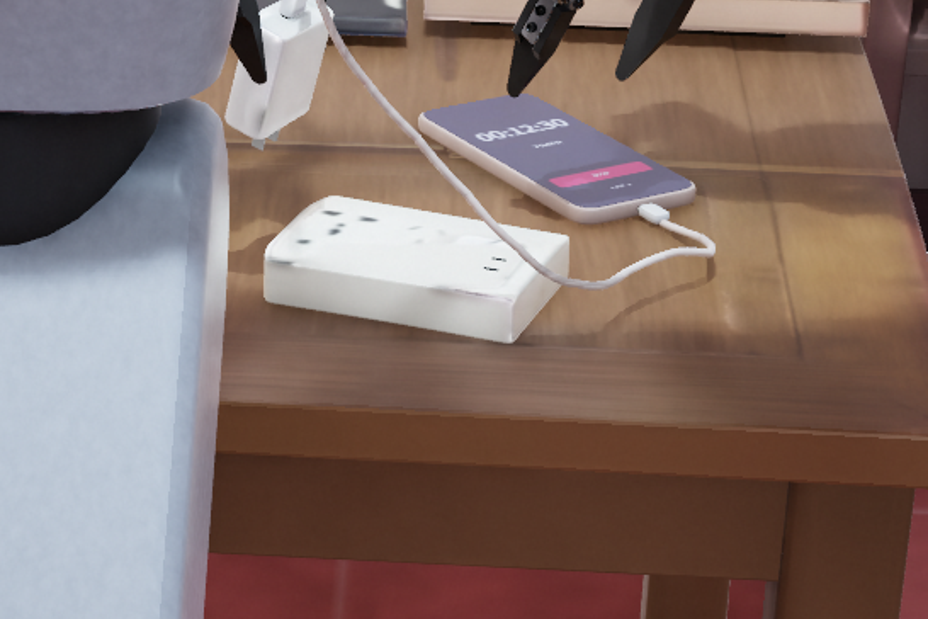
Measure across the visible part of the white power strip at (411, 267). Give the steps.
Real span ≈ 13.8 cm
Edges: (268, 243), (555, 292)
Span in pixels = sqrt((555 - 268)^2 + (292 - 243)^2) = 291 px
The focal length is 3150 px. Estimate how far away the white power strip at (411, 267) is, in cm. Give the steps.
Depth = focal length * real span / span in pixels = 3150 * 13.8 / 291 = 149.4 cm
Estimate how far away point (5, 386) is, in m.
1.196
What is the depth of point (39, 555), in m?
1.174
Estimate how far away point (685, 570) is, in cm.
145.2
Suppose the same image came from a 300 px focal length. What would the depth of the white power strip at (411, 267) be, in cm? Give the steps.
Depth = focal length * real span / span in pixels = 300 * 13.8 / 291 = 14.2 cm
